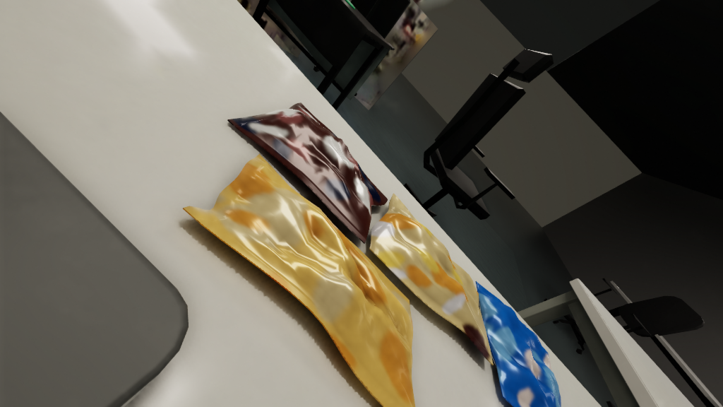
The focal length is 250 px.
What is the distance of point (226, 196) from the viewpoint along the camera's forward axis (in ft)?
0.331

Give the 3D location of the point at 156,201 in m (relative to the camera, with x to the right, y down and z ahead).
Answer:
(-0.070, -0.001, 0.086)

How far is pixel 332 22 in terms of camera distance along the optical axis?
1449mm

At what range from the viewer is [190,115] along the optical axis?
0.120 meters

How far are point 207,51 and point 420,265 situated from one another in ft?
0.633

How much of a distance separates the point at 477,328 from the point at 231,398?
0.465ft

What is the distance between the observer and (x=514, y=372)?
15.6 cm

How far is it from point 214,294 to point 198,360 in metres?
0.019

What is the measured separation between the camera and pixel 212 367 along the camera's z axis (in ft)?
0.227

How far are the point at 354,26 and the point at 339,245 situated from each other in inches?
65.31

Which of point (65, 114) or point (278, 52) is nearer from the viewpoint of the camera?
point (65, 114)

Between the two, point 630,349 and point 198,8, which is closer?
point 198,8

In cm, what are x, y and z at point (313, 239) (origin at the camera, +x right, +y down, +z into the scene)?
(-2.1, 1.6, 10.9)

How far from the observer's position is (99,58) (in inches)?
4.17

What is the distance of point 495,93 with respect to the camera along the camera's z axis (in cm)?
146.0

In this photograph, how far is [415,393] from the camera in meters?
0.109

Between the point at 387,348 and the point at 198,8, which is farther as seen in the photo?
the point at 198,8
